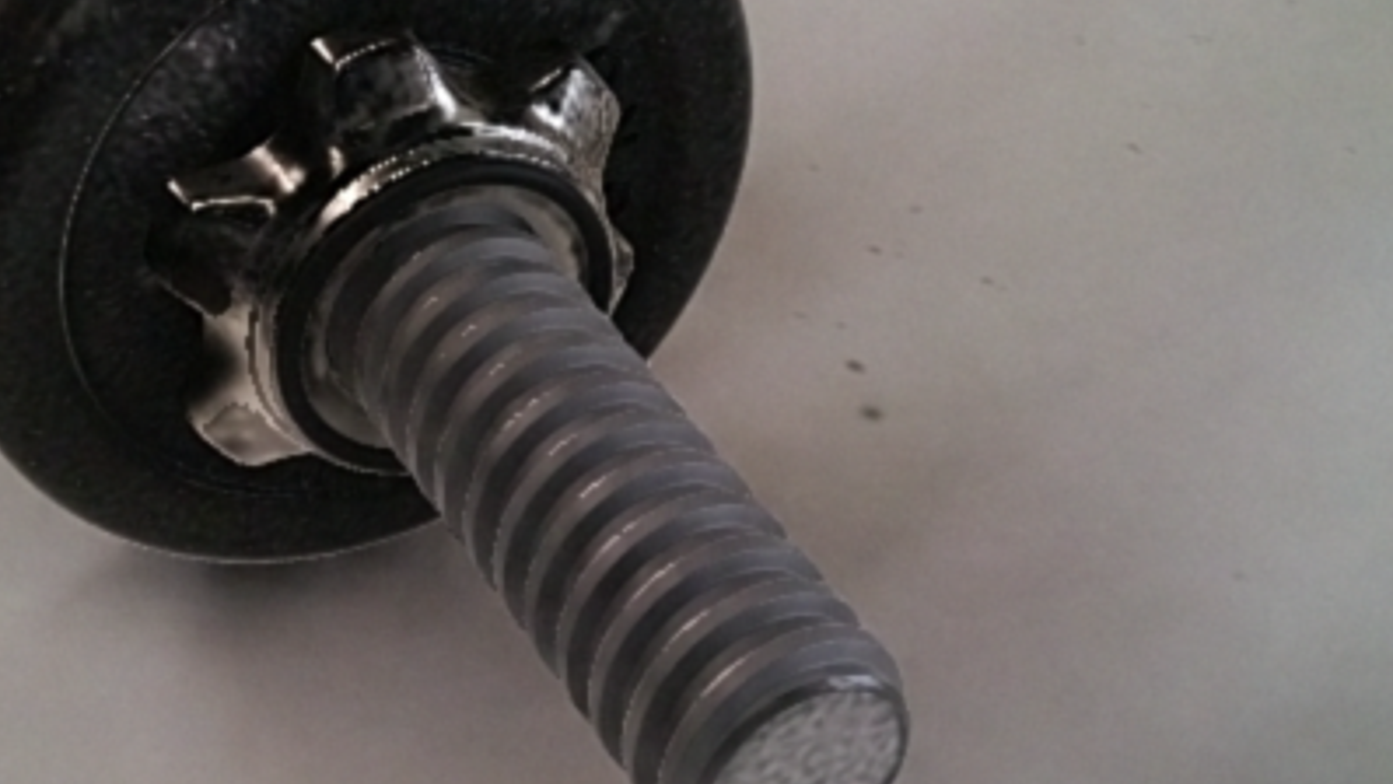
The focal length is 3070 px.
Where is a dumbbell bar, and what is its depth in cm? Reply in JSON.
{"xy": [624, 603], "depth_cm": 26.5}
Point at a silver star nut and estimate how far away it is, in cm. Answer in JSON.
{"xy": [295, 197], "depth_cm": 30.0}
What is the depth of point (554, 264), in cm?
30.6
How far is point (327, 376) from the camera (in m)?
0.309
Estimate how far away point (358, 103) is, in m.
0.299
